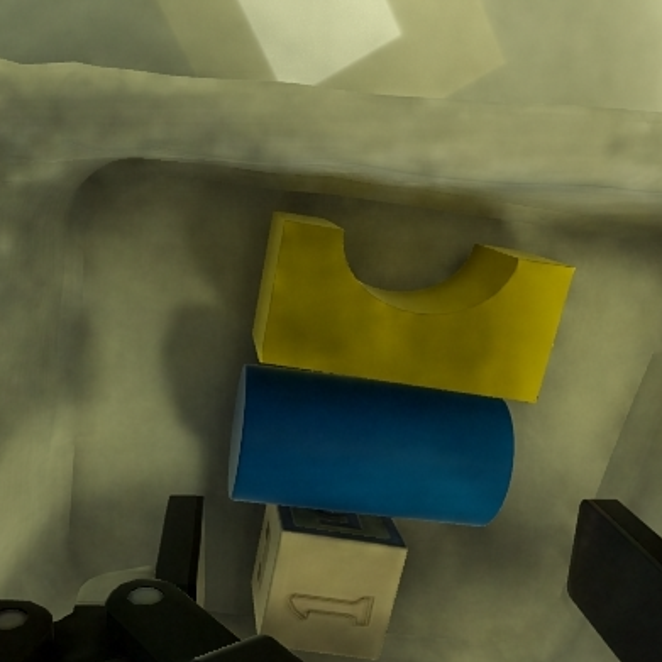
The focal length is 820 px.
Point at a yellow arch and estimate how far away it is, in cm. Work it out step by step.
Position in the image: (503, 317)
Endpoints: (261, 285), (555, 333)
Size in pixels = sqrt((555 - 261)**2 + (333 - 285)**2) = 298 px
Real size ~ 6.2 cm
Depth = focal length * real size / size in pixels = 820 * 6.2 / 298 = 17.1 cm
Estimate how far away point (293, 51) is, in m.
0.186
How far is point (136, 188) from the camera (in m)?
0.184
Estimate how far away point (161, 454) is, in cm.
20.7
